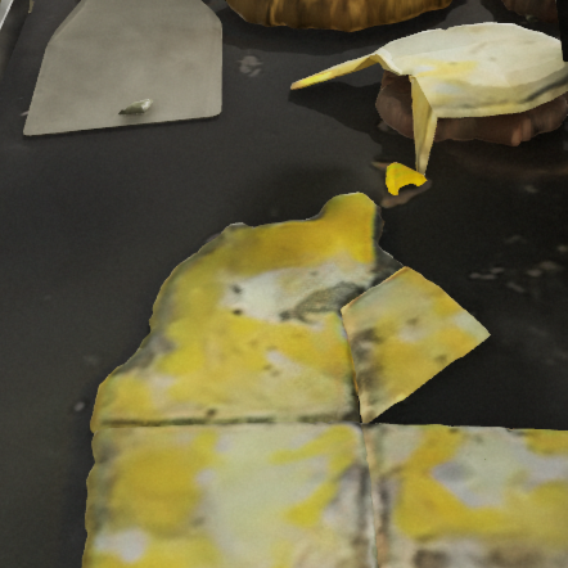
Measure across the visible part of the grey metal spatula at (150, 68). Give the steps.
True size ~ 10.8 cm
Endpoints: (41, 68), (222, 68)
Size in the image = 222 - 41 = 181 px
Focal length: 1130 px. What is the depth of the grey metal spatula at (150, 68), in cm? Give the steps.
Distance = focal length * true size / size in the image = 1130 * 10.8 / 181 = 67.4 cm
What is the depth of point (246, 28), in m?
0.658
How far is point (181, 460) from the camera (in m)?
0.412
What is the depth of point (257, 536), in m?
0.381
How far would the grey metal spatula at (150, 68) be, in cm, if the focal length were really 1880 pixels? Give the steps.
Distance = focal length * true size / size in the image = 1880 * 10.8 / 181 = 112.2 cm
